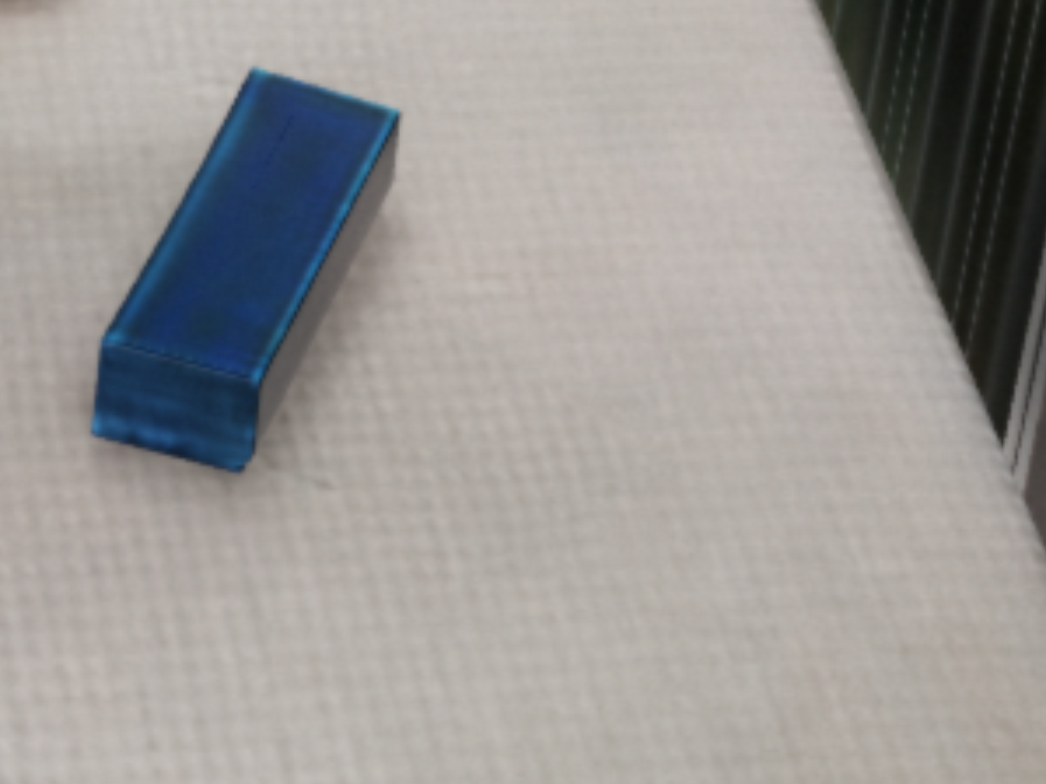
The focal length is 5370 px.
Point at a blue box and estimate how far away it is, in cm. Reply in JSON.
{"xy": [292, 183], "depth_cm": 175.0}
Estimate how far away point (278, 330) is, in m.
1.692
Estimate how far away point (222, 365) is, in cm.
167.5
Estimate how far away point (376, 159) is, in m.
1.769
